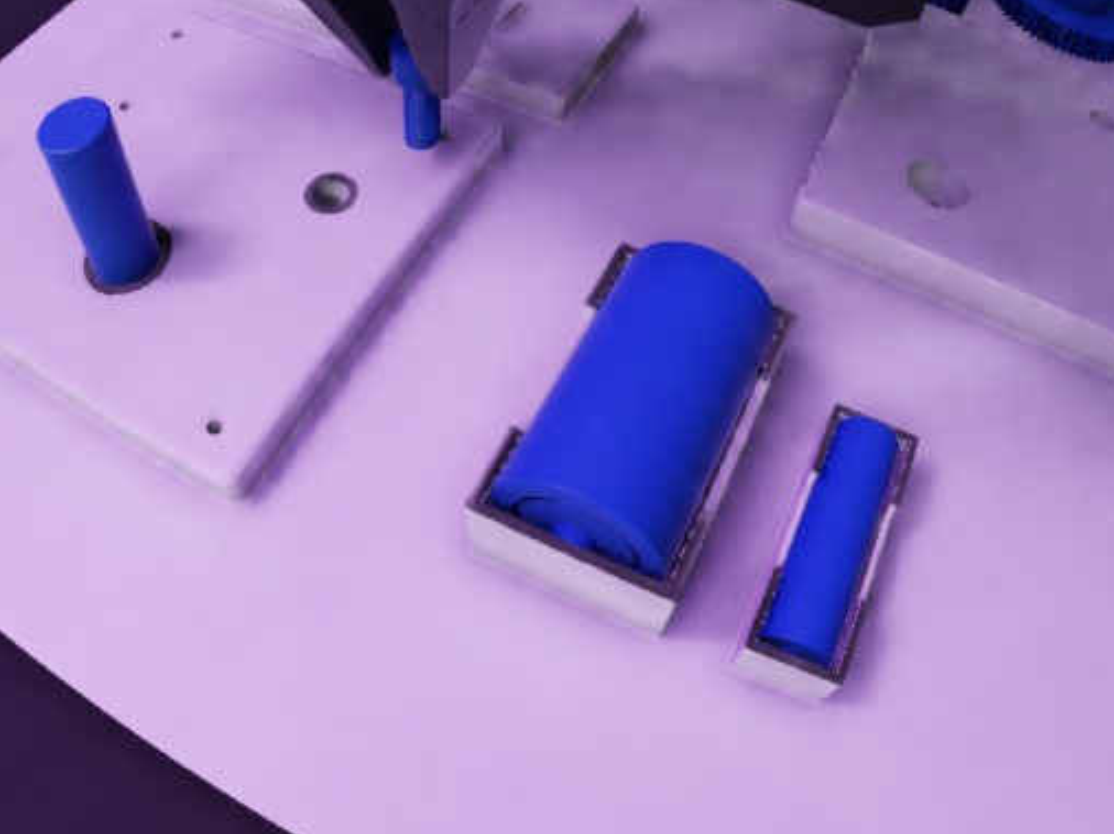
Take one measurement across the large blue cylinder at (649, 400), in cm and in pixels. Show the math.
True size ≈ 3.2 cm
Edges: (568, 361), (728, 438)
Size in pixels = √((728 − 568)² + (438 − 361)²) = 178 px
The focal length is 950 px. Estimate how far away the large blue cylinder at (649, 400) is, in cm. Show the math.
Depth = focal length × true size ÷ size in pixels = 950 × 3.2 ÷ 178 = 17.1 cm
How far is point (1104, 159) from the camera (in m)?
0.247
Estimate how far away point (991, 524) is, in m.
0.189
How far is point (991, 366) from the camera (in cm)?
21.4
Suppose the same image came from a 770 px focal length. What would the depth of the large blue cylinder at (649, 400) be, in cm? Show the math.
Depth = focal length × true size ÷ size in pixels = 770 × 3.2 ÷ 178 = 13.8 cm
